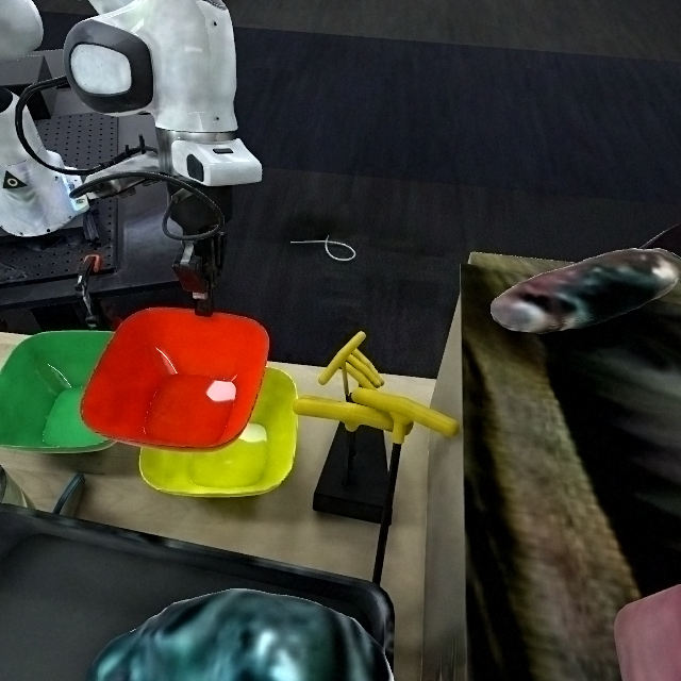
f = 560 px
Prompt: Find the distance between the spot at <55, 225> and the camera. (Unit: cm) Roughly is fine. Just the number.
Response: 108

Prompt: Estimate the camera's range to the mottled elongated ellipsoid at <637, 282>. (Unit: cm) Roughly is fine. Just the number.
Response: 55

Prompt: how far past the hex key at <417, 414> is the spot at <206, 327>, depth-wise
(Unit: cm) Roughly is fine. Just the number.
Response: 17

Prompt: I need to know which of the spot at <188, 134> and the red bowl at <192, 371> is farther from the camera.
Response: red bowl at <192, 371>

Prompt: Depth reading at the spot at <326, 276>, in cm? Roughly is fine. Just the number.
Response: 234

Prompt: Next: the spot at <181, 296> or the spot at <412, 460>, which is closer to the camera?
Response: spot at <412, 460>

